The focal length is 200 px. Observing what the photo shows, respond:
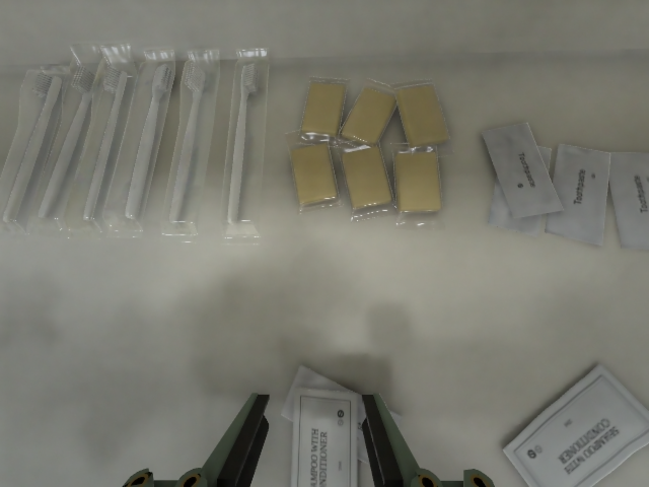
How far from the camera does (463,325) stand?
0.153 m

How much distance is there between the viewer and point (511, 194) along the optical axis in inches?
6.46

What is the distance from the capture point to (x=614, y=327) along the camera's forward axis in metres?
0.146

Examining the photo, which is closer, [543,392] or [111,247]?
[543,392]

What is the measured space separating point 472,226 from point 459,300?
63 millimetres

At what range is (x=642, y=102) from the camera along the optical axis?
0.175m

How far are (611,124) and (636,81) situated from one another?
0.171ft

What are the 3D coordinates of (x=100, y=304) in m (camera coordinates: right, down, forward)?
(-0.201, 0.055, 0.177)

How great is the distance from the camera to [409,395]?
14.8 cm

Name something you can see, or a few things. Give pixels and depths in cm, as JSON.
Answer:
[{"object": "beige soap packet", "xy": [415, 213], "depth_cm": 16.4}, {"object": "white toothpaste packet", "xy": [499, 205], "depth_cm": 16.7}, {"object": "clear toothbrush packet", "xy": [243, 211], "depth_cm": 17.0}]

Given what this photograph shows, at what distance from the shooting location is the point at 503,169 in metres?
0.169

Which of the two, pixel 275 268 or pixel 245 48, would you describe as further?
pixel 245 48

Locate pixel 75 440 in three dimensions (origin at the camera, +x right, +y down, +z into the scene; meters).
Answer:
(-0.200, 0.158, 0.158)

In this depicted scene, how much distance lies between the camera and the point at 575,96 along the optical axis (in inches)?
7.12

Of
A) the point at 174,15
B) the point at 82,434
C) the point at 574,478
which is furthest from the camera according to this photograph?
the point at 174,15

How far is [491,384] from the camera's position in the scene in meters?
0.145

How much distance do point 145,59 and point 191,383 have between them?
0.341m

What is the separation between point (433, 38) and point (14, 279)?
460mm
